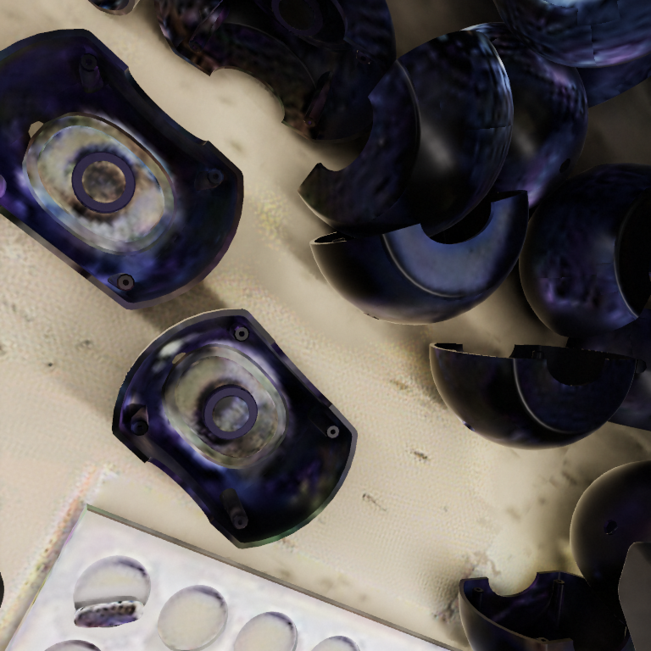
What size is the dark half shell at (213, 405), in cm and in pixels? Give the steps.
Actual span ≈ 8.6 cm
Edges: (150, 342), (320, 512)
Span in pixels = √((320 − 150)² + (512 − 342)²) = 240 px
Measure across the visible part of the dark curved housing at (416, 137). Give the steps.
Actual span ≈ 5.1 cm
Edges: (370, 102), (488, 191)
Span in pixels = √((488 − 370)² + (191 − 102)²) = 148 px
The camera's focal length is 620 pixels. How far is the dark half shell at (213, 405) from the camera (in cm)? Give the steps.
Distance = focal length × actual span ÷ span in pixels = 620 × 8.6 ÷ 240 = 22.2 cm
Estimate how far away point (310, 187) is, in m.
0.222
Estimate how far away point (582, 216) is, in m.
0.254
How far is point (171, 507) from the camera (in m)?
0.245
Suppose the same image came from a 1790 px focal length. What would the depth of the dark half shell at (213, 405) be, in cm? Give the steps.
Distance = focal length × actual span ÷ span in pixels = 1790 × 8.6 ÷ 240 = 64.1 cm
